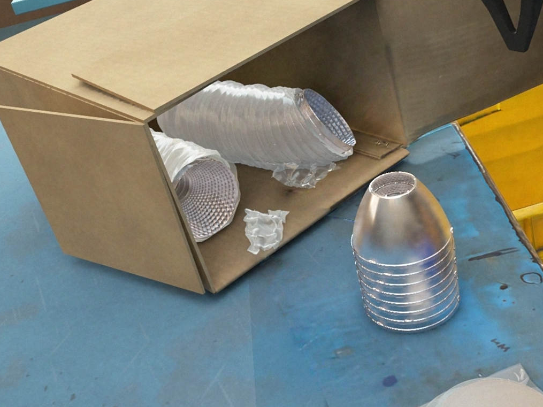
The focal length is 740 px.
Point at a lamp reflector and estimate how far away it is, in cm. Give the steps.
Pixel: (381, 227)
Endpoints: (352, 248), (437, 200)
Size in pixels = √((437 - 352)² + (248 - 200)²) = 98 px
True size ≈ 6.7 cm
Distance from the camera = focal length × true size / size in pixels = 740 × 6.7 / 98 = 50.6 cm
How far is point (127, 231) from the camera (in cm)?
60.8
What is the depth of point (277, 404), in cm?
50.6
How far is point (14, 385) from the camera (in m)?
0.587
